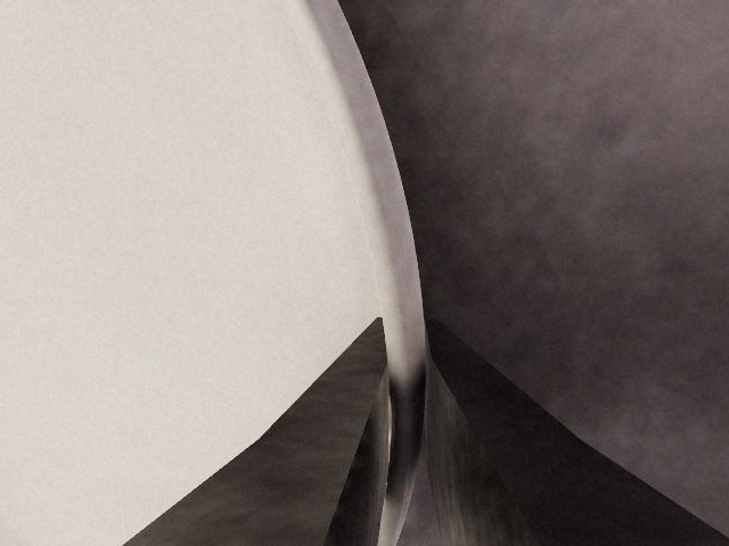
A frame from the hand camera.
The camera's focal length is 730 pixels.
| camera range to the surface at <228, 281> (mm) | 134 |
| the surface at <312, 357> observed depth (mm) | 129 |
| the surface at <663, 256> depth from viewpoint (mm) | 139 |
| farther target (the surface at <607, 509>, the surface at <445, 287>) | surface at <445, 287> |
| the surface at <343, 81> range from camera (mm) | 76 |
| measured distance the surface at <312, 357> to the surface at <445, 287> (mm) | 48 |
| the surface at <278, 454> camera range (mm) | 68 |
